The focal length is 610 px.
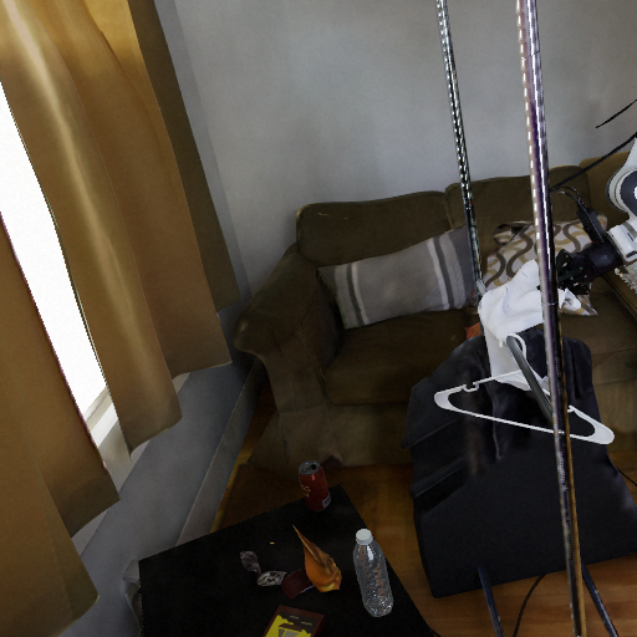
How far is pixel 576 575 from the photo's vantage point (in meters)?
1.130

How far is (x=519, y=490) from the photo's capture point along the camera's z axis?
163.8cm

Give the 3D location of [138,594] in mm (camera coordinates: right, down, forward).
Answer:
(-491, 753, 1672)

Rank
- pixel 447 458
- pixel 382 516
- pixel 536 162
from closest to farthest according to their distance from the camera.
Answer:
pixel 536 162 < pixel 447 458 < pixel 382 516

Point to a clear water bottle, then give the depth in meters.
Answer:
(367,556), 1.185 meters

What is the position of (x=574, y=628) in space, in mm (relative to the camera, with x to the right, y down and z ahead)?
(499, 605, 1194)

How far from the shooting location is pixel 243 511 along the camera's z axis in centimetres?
228.7

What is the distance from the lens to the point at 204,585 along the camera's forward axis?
142.9cm

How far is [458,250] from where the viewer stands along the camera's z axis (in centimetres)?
247.5

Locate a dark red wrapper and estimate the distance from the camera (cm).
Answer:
[294, 584], 136.4 cm

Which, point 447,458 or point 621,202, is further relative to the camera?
point 447,458

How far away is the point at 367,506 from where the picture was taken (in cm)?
217.7

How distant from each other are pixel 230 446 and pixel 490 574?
1202 millimetres

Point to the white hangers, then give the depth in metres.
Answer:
(442, 397), 1.518 metres

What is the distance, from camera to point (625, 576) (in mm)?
1714

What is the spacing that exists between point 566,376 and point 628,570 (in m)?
0.639

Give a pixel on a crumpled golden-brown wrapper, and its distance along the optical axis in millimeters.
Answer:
[321, 572], 1286 millimeters

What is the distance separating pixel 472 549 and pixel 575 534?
0.659 m

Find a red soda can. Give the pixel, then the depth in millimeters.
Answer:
(309,479), 1530 millimeters

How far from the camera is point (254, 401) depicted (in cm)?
296.0

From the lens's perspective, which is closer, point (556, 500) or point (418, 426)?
point (418, 426)

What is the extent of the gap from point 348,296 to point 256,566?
1356 millimetres

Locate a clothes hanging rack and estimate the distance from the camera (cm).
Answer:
[555,414], 100.0 cm
